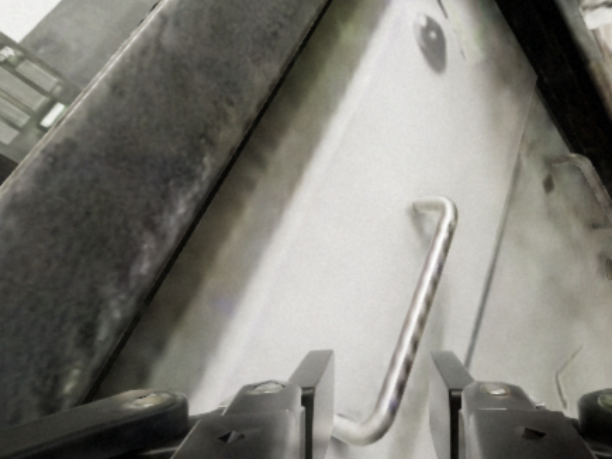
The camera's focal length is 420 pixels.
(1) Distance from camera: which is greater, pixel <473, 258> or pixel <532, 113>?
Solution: pixel <532, 113>
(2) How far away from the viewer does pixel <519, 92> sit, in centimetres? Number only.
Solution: 27.3
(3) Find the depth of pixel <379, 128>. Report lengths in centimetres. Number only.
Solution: 19.1
